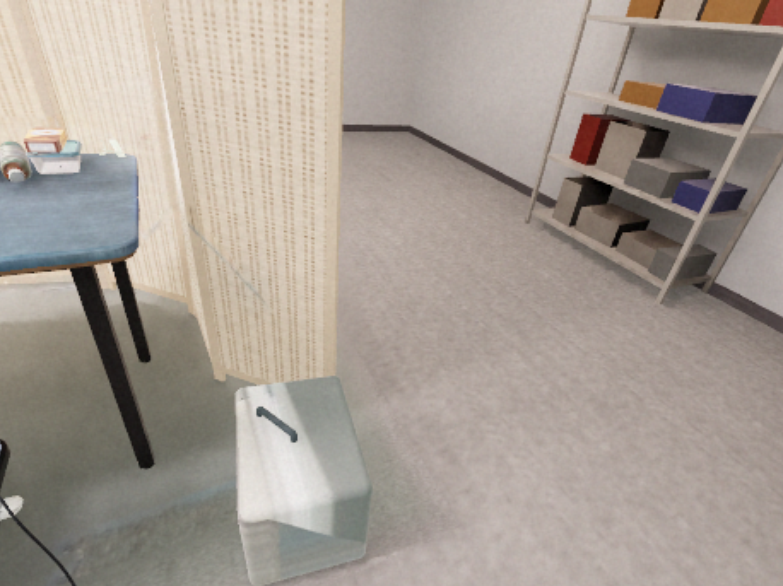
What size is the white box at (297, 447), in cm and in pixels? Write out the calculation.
Real span ≈ 48.8 cm
Endpoints: (288, 381), (314, 570)
Apparent span = √((314 − 288)² + (570 − 381)²) = 191 px
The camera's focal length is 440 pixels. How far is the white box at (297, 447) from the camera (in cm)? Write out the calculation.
Depth = focal length × real span ÷ apparent span = 440 × 48.8 ÷ 191 = 112.4 cm
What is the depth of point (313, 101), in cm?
102.4
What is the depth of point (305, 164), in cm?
111.1
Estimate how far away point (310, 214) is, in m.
1.179
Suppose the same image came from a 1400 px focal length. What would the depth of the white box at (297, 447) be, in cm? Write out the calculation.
Depth = focal length × real span ÷ apparent span = 1400 × 48.8 ÷ 191 = 357.7 cm
